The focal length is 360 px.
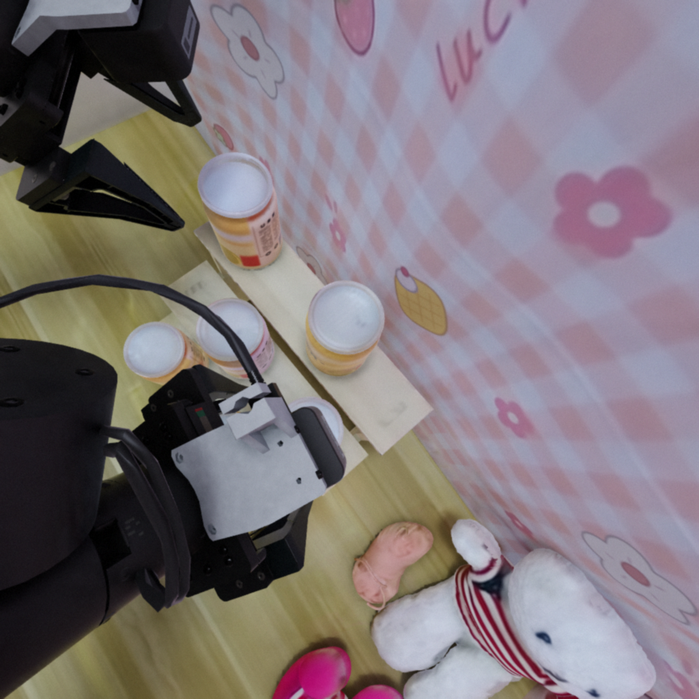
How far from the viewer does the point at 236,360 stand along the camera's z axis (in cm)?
33.1

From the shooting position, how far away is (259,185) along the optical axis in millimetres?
298

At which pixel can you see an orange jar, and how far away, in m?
[241,186], 0.295 m

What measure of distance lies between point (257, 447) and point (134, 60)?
0.620 feet

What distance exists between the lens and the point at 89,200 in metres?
0.229

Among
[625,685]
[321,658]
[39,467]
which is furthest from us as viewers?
[321,658]

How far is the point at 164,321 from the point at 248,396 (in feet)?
1.252

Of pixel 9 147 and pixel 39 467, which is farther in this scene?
pixel 9 147

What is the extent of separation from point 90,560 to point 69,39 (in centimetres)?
25.4

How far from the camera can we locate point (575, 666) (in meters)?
0.316

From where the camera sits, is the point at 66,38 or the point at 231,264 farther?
the point at 231,264

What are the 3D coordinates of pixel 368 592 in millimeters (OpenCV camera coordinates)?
(24, 300, 443)

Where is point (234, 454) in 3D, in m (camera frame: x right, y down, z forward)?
(-0.056, 0.051, 0.176)

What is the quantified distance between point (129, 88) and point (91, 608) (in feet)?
1.054

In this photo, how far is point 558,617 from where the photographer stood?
32.5 cm

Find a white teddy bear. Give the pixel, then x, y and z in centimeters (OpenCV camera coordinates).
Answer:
(566, 611), at (19.7, 23.8, 32.5)

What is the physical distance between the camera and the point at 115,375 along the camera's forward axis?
4.97 inches

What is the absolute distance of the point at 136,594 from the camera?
0.160 metres

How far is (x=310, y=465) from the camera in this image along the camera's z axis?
0.567 ft
